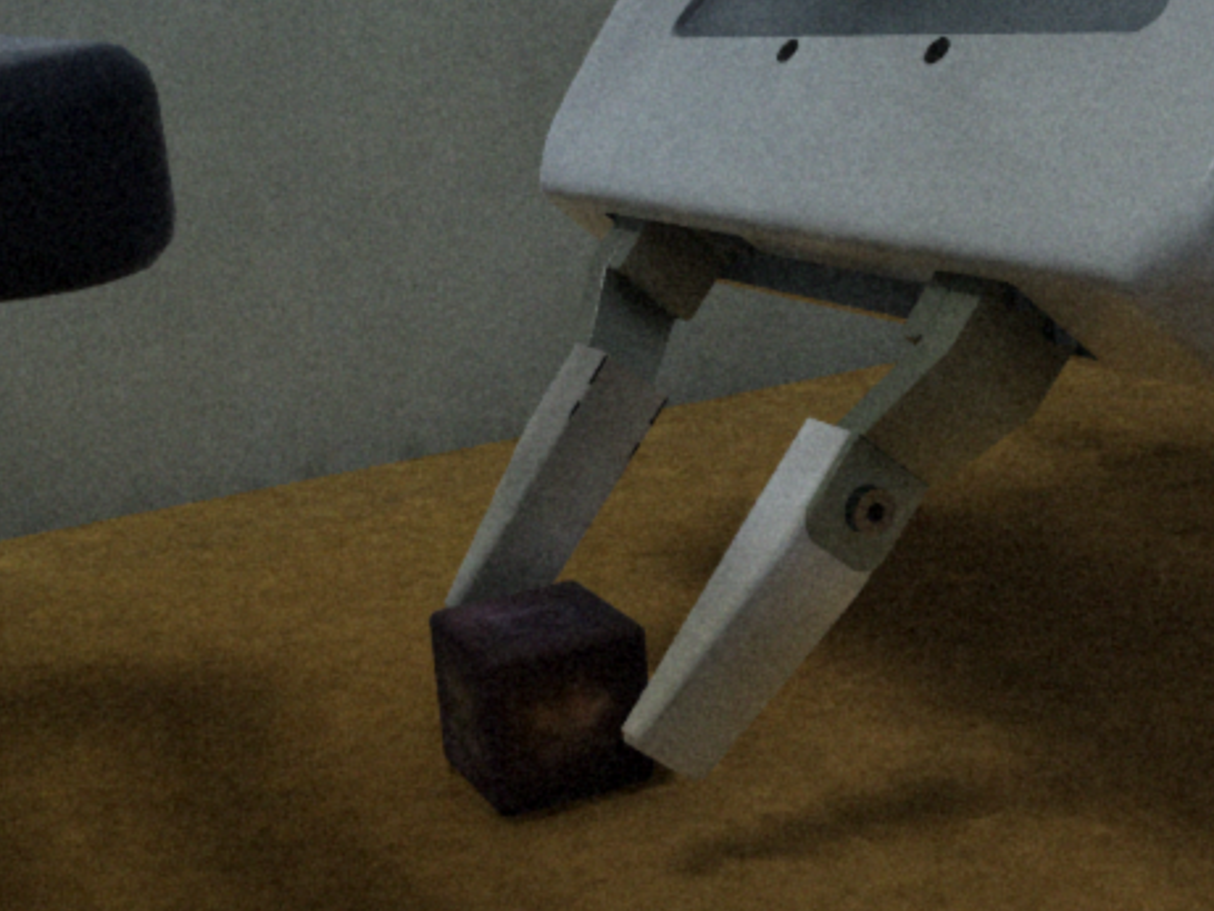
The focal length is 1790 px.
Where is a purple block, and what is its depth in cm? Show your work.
Pixel: (533, 743)
Endpoints: (521, 591), (569, 802)
Size in the image = sqrt((569 - 521)^2 + (802 - 591)^2) = 216 px
True size ≈ 4.2 cm
Distance from the camera = focal length * true size / size in the image = 1790 * 4.2 / 216 = 34.8 cm
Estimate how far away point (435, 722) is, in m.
0.370
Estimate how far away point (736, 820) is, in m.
0.318
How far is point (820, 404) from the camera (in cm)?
57.9
